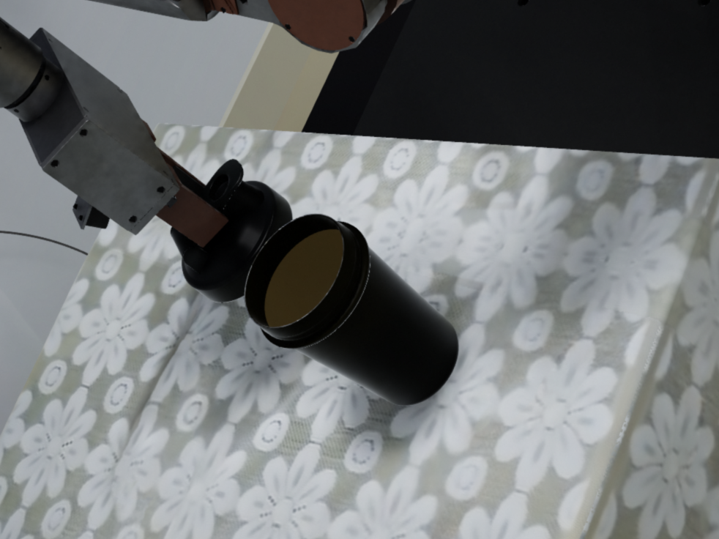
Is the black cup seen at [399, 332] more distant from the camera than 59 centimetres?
yes
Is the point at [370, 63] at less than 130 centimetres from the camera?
no
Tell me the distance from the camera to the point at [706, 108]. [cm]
135 centimetres
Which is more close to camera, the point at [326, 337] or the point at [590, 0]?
the point at [326, 337]
